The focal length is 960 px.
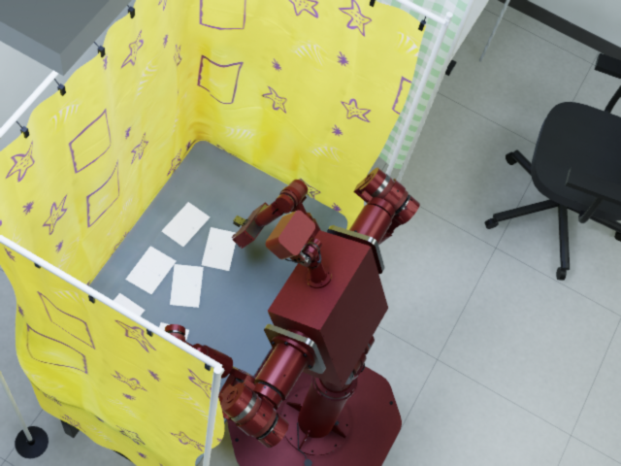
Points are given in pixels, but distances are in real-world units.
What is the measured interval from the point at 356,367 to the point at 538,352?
141.2 centimetres

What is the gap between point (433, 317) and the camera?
394.8 centimetres

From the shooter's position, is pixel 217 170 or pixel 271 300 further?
pixel 217 170

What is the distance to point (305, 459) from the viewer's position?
3.374 meters

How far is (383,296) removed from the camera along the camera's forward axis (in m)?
2.732

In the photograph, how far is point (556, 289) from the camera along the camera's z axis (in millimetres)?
4083

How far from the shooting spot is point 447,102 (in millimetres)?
4471

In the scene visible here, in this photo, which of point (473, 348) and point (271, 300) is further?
point (473, 348)

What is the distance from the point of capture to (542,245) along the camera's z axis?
4178 millimetres

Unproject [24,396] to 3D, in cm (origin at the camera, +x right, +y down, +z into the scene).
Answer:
(-107.1, 61.3, 358.3)

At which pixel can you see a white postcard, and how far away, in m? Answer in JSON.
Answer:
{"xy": [223, 254], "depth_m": 3.135}

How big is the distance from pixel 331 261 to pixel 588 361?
1824mm

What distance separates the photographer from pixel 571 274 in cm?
412.9

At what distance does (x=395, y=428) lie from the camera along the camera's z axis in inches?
136.53

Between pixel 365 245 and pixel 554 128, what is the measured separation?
1.623 m

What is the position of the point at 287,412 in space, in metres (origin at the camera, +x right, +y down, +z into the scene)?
(-0.082, 0.643, 3.435)

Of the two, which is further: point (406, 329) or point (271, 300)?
point (406, 329)

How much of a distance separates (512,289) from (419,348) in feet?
1.658
